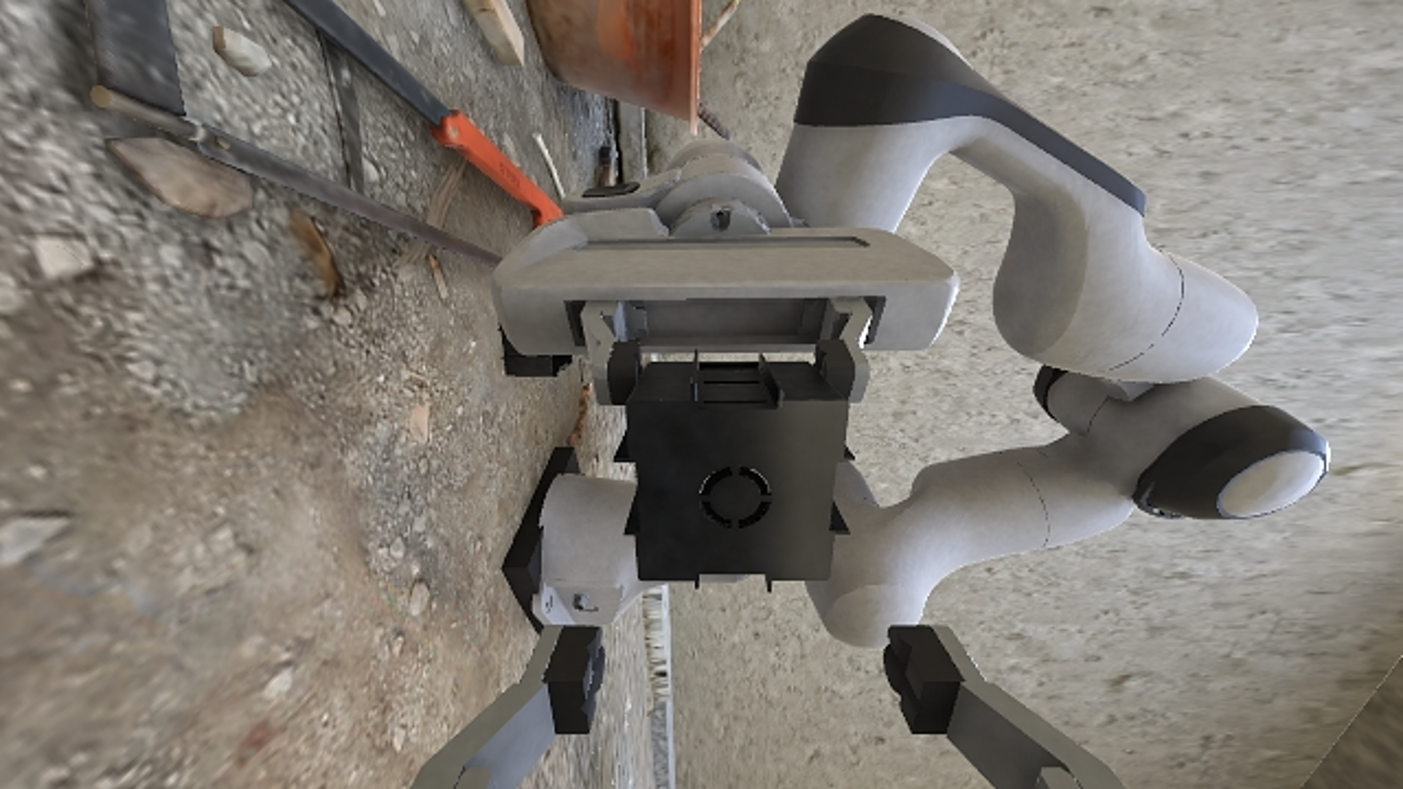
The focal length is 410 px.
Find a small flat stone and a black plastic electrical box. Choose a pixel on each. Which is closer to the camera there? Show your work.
Small flat stone: at (204, 187), depth ≈ 15.2 cm
Black plastic electrical box: at (691, 437), depth ≈ 11.9 cm
Compare the depths: 11.9 < 15.2
Answer: black plastic electrical box
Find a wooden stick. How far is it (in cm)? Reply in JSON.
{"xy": [492, 27], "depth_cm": 34.8}
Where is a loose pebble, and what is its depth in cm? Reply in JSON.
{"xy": [242, 51], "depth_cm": 16.4}
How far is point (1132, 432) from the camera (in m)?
0.374
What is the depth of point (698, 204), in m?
0.212
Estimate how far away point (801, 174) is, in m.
0.270
